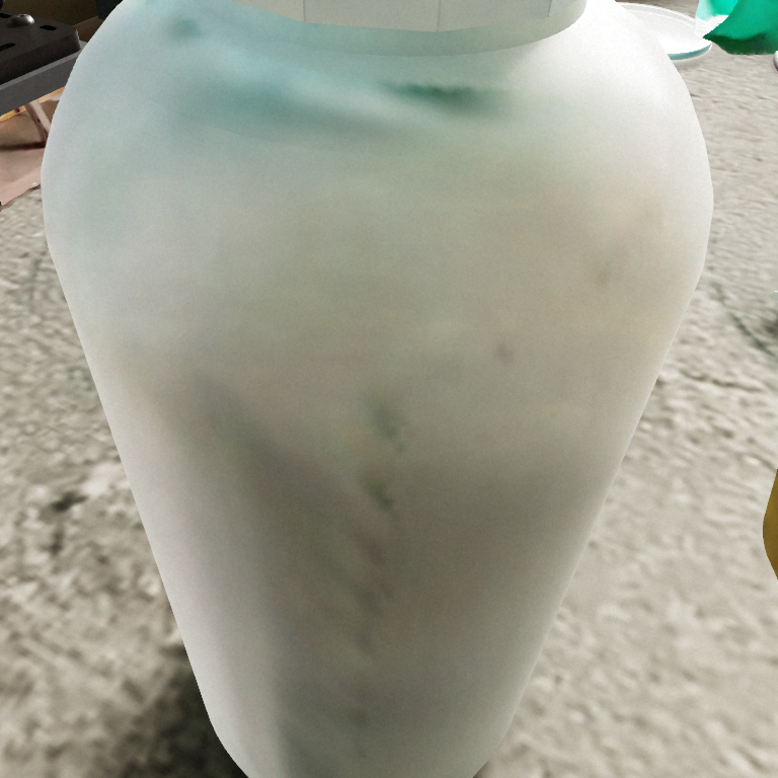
In the left-right direction, the point at 540,641 is displaced from the claw by 0.025 metres right.
The off-center distance of the point at 4,70 from the gripper centerline is 0.201 metres left.
Horizontally, the point at 253,756 is offset from the gripper to the left.
The gripper's remaining advance to be level with the point at 253,756 is 0.018 metres.
